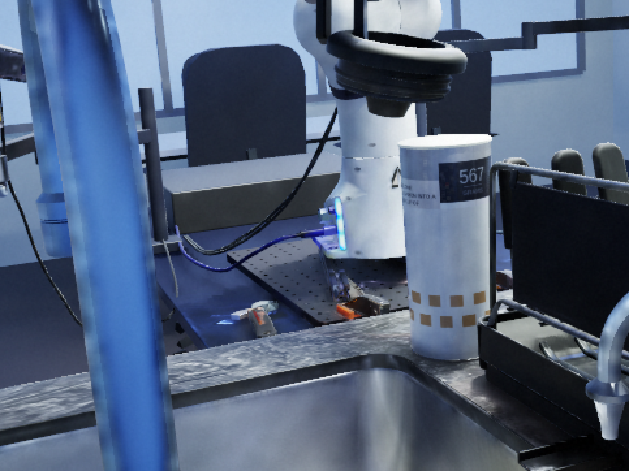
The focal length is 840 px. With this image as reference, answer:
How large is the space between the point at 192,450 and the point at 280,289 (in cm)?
55.7

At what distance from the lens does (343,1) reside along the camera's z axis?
1.07 metres

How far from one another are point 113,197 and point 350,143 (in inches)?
40.21

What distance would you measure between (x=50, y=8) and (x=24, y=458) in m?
0.53

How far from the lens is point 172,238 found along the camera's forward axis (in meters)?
1.57

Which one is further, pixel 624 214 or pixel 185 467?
pixel 185 467

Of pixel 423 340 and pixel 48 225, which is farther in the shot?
pixel 423 340

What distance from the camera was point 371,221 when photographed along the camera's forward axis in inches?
46.69

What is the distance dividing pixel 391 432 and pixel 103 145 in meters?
0.60

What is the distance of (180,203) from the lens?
170.5 centimetres

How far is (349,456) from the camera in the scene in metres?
0.73

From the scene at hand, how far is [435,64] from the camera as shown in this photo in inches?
19.56

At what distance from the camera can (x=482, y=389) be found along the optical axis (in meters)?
0.63

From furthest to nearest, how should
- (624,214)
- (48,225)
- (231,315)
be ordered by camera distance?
(231,315) > (624,214) > (48,225)

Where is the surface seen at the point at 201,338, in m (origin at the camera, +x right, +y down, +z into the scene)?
(-0.145, 0.133, 1.084)

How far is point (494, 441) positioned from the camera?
58.5cm

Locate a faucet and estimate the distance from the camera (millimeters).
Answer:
(98, 150), 171 millimeters

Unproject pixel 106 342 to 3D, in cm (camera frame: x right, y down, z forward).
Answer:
(-4.4, 2.3, 17.9)
